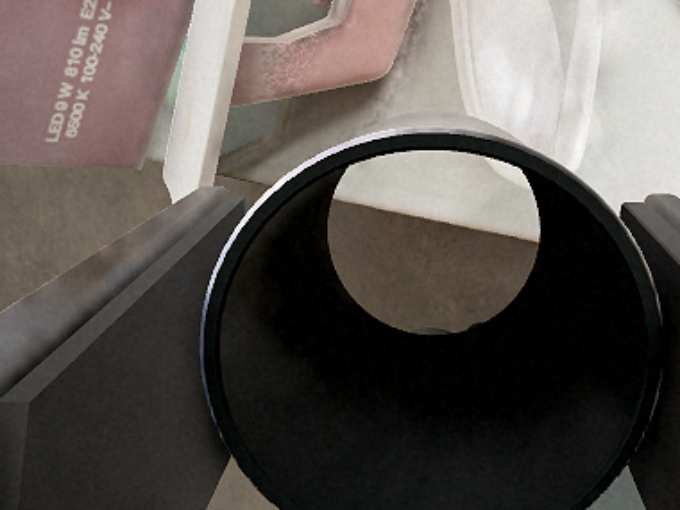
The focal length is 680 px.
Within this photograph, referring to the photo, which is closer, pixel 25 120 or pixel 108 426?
pixel 108 426

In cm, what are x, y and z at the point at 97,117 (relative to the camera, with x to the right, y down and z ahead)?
(-10.0, -5.7, 30.6)

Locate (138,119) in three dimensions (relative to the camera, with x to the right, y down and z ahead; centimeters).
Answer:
(-8.8, -6.0, 32.4)

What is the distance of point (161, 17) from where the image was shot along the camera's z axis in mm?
304

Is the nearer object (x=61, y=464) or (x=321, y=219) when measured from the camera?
(x=61, y=464)

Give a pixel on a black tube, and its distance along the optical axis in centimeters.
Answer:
(555, 383), 9.3 centimeters

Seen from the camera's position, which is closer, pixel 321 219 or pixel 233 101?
pixel 321 219

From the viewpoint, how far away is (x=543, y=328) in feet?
0.373

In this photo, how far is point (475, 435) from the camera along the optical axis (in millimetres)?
96

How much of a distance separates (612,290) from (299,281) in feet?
0.177

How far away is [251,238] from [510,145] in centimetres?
2.6

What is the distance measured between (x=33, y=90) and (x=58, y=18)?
0.093 ft

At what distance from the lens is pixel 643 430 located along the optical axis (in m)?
0.065

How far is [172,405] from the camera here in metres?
0.066

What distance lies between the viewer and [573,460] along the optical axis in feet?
0.242

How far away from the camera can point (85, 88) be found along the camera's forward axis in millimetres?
293

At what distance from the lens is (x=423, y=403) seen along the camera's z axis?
11.1 cm

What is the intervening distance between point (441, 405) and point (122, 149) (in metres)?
0.255
